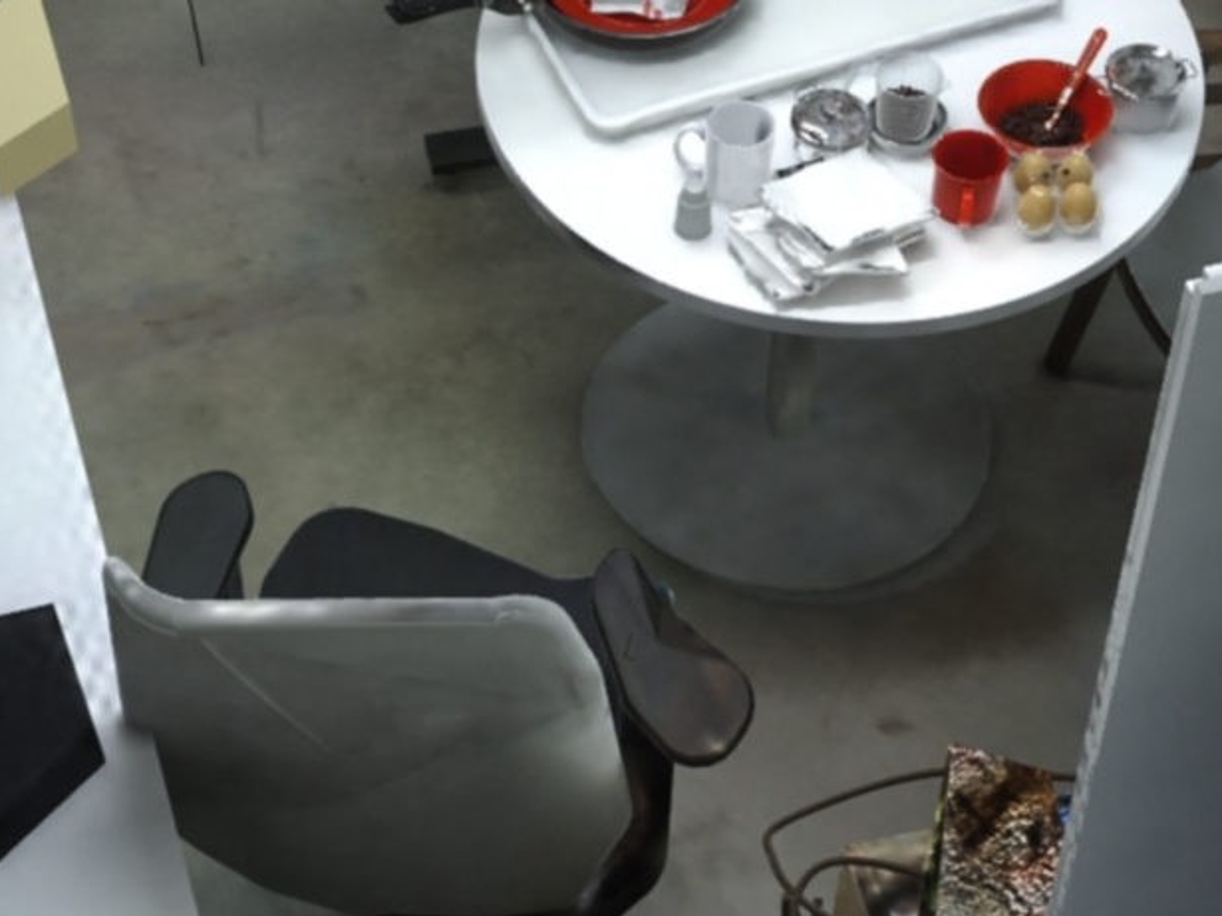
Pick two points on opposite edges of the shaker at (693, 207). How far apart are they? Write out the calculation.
True size: about 7.7 cm
Edges: (693, 177), (693, 240)
Size in pixels = 240 - 177 = 63 px
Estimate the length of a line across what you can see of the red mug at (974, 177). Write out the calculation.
True size: about 7.9 cm
Edges: (934, 176), (1001, 179)
Size in pixels = sqrt((1001 - 934)^2 + (179 - 176)^2) = 67 px
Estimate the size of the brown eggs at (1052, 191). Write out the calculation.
True size: about 10.3 cm
Edges: (1011, 201), (1096, 182)
Size in pixels = sqrt((1096 - 1011)^2 + (201 - 182)^2) = 87 px
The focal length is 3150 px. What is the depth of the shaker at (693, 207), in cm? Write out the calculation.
Distance = focal length * true size / size in pixels = 3150 * 7.7 / 63 = 385.0 cm
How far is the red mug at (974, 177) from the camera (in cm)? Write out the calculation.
Distance = focal length * true size / size in pixels = 3150 * 7.9 / 67 = 371.4 cm
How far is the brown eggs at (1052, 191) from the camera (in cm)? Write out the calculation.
Distance = focal length * true size / size in pixels = 3150 * 10.3 / 87 = 372.9 cm
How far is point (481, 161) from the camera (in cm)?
476.3
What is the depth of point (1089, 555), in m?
4.372
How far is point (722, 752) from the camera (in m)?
3.333
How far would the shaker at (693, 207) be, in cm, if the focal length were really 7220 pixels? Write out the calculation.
Distance = focal length * true size / size in pixels = 7220 * 7.7 / 63 = 882.4 cm
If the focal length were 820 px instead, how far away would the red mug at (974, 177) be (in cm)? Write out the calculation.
Distance = focal length * true size / size in pixels = 820 * 7.9 / 67 = 96.7 cm
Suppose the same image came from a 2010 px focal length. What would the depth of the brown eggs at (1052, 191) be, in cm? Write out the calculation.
Distance = focal length * true size / size in pixels = 2010 * 10.3 / 87 = 238.0 cm
